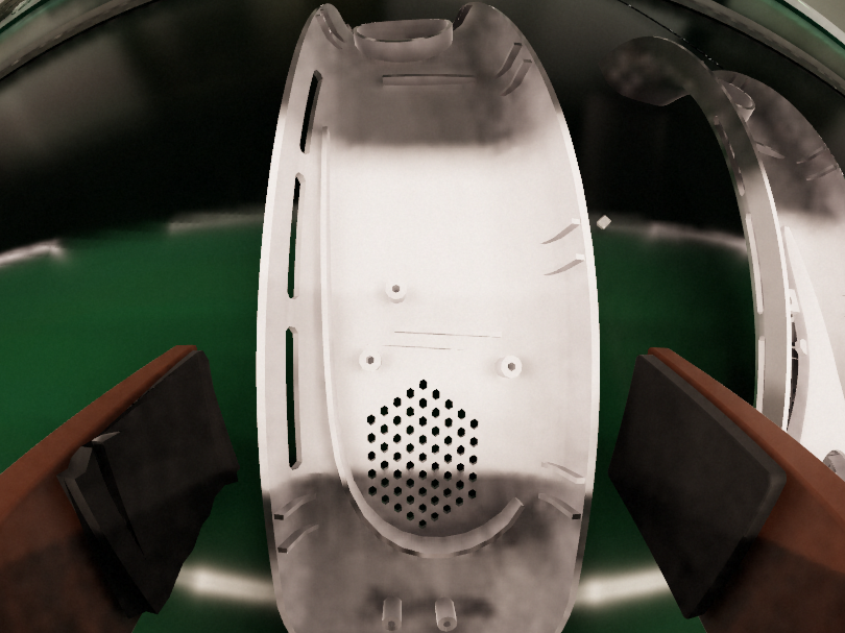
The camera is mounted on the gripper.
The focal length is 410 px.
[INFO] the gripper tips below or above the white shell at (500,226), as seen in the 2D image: below
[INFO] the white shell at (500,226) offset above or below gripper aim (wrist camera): 1.2 in up
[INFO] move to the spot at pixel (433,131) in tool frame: 0.1 in right, 2.0 in up, 1.4 in forward
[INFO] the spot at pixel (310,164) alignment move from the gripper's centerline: 0.9 in left, 1.7 in up
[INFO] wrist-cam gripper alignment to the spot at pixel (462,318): 0.3 in right, 0.5 in up
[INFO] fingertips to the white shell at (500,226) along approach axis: 0.9 in
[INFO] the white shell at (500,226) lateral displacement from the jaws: 0.6 in right
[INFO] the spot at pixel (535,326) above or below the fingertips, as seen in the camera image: above
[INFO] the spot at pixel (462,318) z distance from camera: 3.0 in
